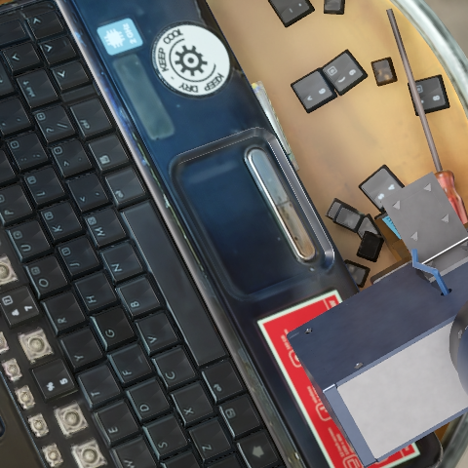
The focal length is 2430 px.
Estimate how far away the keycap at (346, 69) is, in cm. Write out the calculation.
Actual span: about 1.8 cm
Opposite edges: (329, 82), (357, 62)
Span in the image = sqrt((357 - 329)^2 + (82 - 62)^2) = 34 px
Depth = focal length * actual span / span in the image = 2430 * 1.8 / 34 = 128.6 cm
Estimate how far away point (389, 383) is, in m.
1.033
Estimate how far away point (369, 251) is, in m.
1.201
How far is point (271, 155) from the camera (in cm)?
118.9
